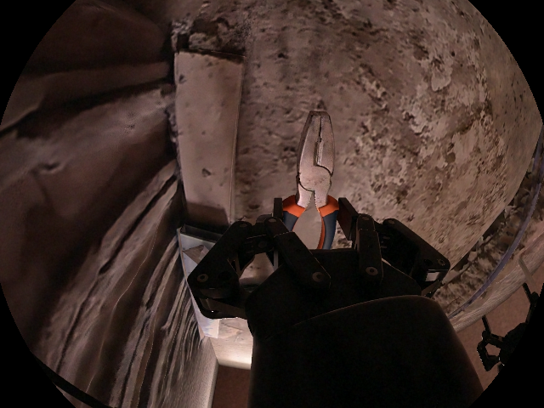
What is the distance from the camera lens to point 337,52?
0.18 m

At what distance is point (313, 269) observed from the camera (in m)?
0.08

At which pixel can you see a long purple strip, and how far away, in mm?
(467, 304), 679 mm

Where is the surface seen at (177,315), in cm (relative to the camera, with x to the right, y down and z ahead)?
(-23.2, 27.3, 38.3)

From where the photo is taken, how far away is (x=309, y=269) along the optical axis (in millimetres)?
78

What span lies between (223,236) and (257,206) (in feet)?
0.76

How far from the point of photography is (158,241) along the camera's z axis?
0.30 meters

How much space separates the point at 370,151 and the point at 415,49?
177 millimetres

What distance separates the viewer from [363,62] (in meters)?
0.18

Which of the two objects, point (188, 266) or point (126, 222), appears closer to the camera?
point (126, 222)

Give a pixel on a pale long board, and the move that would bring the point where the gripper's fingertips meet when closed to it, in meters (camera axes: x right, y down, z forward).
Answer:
(200, 93), offset (-0.129, -0.148, 0.044)

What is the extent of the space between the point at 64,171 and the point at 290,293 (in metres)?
0.17

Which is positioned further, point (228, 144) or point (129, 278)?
point (228, 144)

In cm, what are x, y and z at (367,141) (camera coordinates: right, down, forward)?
(13.9, -9.1, 25.1)

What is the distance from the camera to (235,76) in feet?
0.66

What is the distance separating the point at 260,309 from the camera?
6.7 centimetres

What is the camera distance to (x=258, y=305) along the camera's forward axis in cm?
6.9

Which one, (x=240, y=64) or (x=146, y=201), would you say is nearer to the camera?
(x=240, y=64)

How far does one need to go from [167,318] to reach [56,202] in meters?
0.37
